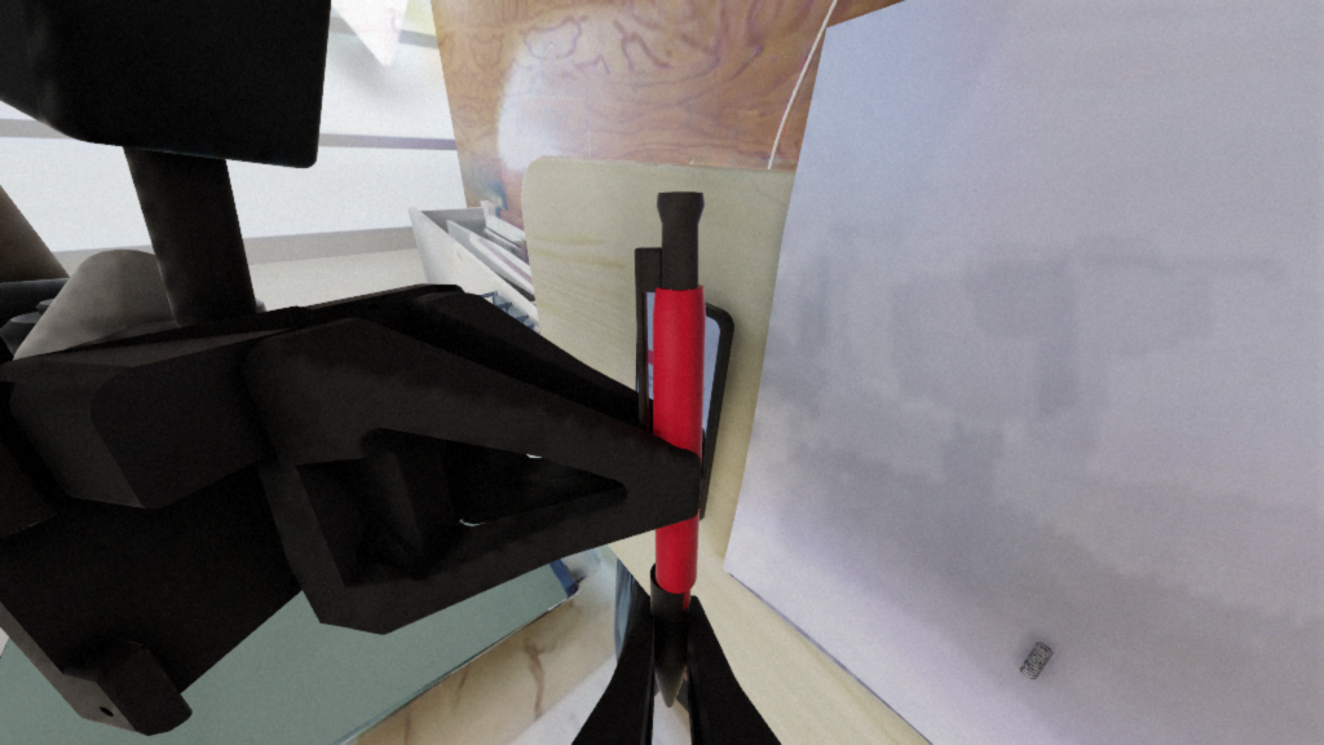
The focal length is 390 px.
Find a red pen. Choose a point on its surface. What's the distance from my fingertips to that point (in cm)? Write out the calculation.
Where the fingertips would meet: at (670, 609), depth ~ 11.5 cm
Red pen: at (679, 352), depth ~ 7.2 cm
Ahead = object depth - fingertip depth = 7.2 - 11.5 = -4.3 cm
Right of the fingertips ~ 0.1 cm
Down from the fingertips ~ -7.4 cm
Distance = sqrt(ahead**2 + right**2 + down**2) = sqrt((-4.3)**2 + 0.1**2 + (-7.4)**2) = 8.6 cm
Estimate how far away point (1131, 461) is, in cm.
10.3
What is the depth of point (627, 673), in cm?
8.2
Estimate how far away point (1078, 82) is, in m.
0.09
